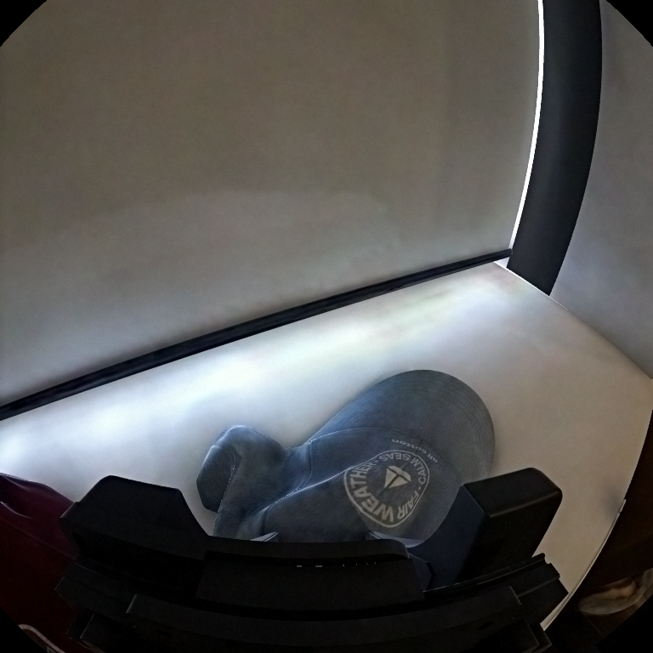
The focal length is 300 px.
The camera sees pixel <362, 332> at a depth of 36.1 cm.
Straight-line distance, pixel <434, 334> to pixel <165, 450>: 32.9 cm.
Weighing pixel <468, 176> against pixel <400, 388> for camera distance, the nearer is pixel <400, 388>.
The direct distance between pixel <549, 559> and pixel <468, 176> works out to 43.7 cm.
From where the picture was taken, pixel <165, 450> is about 22.7 cm away.
